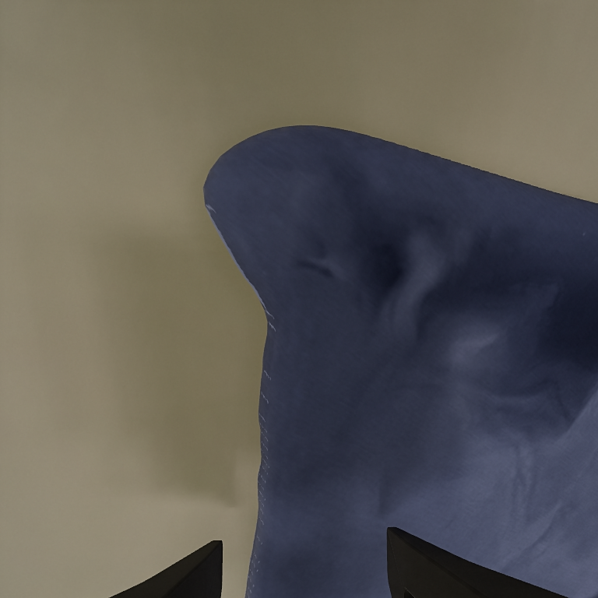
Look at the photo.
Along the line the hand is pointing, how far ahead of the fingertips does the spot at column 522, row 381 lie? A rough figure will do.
1 centimetre
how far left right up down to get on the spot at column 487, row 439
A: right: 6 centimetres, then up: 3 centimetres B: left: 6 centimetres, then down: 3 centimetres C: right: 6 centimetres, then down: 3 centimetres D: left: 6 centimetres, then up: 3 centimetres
A
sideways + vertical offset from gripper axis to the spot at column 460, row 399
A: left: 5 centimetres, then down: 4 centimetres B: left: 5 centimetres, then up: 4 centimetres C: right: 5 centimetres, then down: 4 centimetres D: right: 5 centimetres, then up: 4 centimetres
D
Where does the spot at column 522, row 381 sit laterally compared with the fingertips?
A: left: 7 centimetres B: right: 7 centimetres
B
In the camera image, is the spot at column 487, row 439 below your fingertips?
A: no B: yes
A
